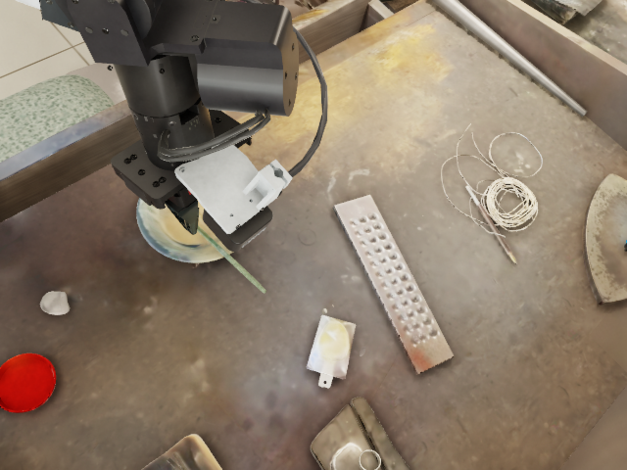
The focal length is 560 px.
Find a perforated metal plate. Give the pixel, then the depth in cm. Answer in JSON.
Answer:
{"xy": [394, 286], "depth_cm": 59.5}

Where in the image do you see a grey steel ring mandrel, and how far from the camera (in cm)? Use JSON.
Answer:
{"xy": [476, 26], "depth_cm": 80.0}

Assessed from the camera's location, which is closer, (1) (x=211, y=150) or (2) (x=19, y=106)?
(1) (x=211, y=150)

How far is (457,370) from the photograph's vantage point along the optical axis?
0.571 m

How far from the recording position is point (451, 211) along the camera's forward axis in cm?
66.2

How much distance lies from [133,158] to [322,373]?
26.5cm

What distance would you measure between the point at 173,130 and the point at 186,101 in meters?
0.026

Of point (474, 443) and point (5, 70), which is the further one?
point (5, 70)

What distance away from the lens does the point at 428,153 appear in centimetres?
69.7

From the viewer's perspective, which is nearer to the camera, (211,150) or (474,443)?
(211,150)

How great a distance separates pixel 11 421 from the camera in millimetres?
482

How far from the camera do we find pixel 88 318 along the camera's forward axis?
21.02 inches

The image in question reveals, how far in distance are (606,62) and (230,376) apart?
604mm

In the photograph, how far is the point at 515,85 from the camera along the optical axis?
0.779 m

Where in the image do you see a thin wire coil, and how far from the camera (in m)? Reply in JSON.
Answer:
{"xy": [520, 184], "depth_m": 0.689}

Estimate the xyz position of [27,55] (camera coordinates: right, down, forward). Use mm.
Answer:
(-852, -536, 1666)

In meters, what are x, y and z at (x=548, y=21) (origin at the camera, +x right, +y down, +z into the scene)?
(0.316, -0.288, 0.752)

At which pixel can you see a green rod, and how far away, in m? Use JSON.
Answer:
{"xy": [225, 255], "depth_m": 0.556}

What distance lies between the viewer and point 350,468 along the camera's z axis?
49.9cm

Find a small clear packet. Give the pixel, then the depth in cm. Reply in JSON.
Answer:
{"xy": [340, 338], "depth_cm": 55.3}

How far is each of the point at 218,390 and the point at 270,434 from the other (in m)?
0.063

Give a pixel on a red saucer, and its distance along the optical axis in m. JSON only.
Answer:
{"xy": [25, 379], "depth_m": 0.497}

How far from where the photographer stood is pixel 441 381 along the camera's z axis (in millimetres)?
563
